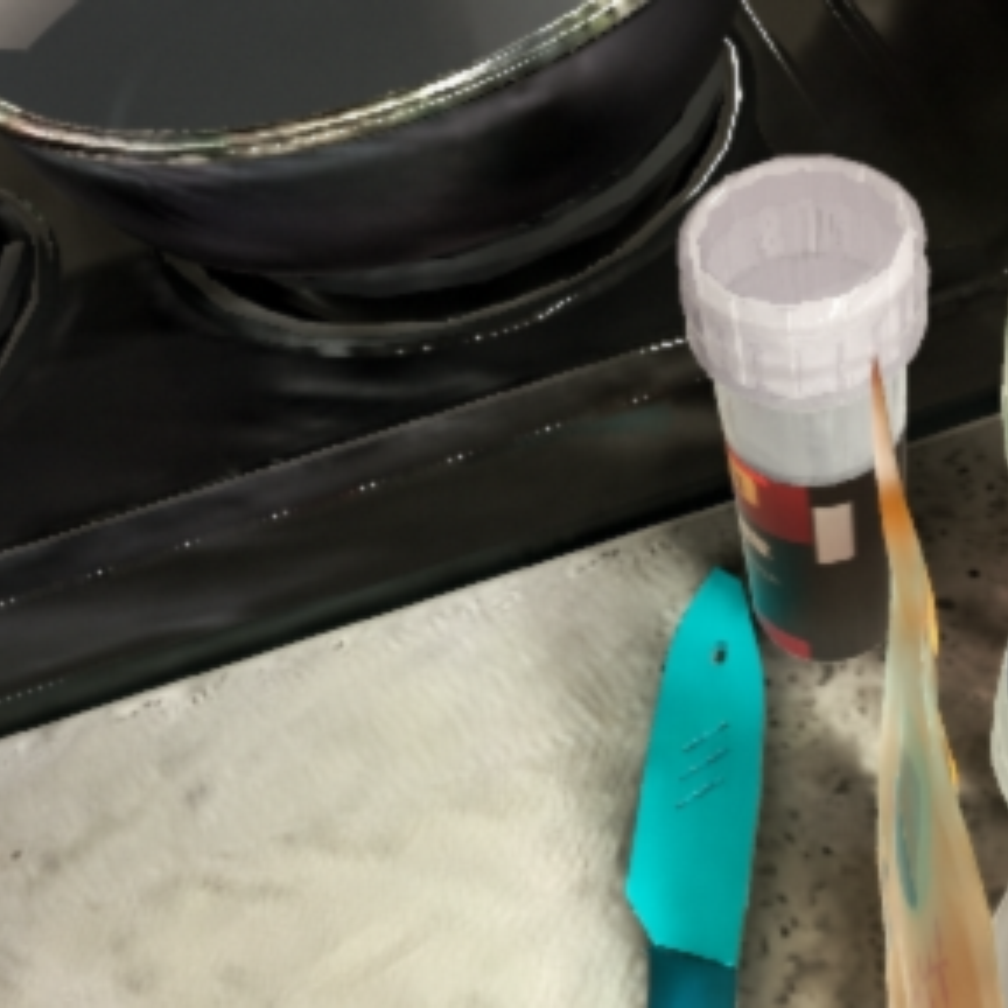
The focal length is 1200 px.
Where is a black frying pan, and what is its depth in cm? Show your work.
Location: (610, 103)
Edge pixels: (101, 220), (692, 97)
Apparent size = sqrt((692 - 101)^2 + (220 - 97)^2) = 604 px
Real size: about 17.6 cm
Distance from the camera = focal length * real size / apparent size = 1200 * 17.6 / 604 = 35.0 cm
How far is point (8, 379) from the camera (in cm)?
38.7
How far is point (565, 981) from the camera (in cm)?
29.3
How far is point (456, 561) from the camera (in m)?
0.36
